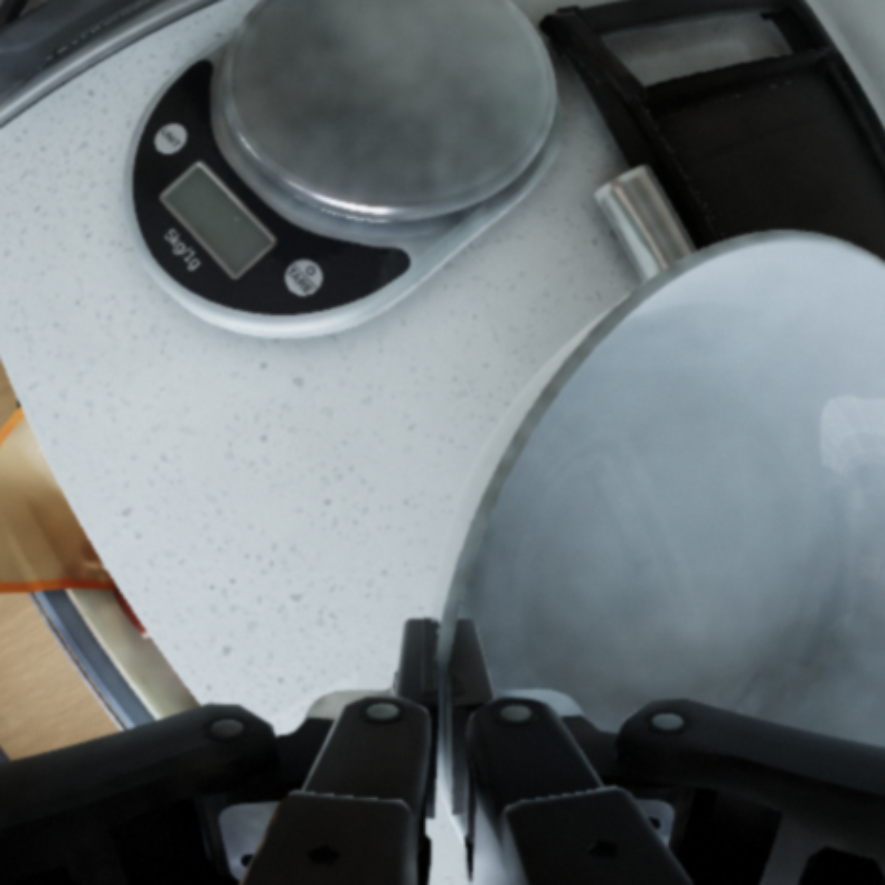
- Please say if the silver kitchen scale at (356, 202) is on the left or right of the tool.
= left
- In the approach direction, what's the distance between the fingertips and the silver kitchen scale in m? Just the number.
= 0.089
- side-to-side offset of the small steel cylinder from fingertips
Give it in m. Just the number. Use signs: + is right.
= 0.088
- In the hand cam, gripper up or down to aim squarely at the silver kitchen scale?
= up
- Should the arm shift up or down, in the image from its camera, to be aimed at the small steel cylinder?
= up
